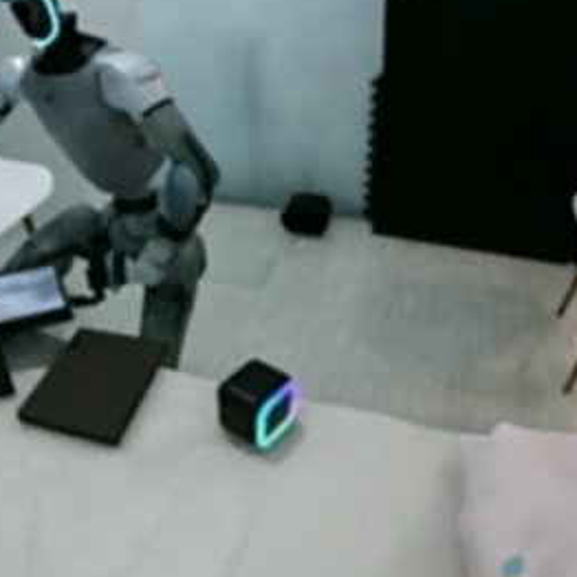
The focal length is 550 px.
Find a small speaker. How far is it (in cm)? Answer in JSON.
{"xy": [267, 401], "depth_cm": 60.2}
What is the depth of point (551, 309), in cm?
151.0
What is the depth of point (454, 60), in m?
1.598
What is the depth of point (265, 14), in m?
1.880
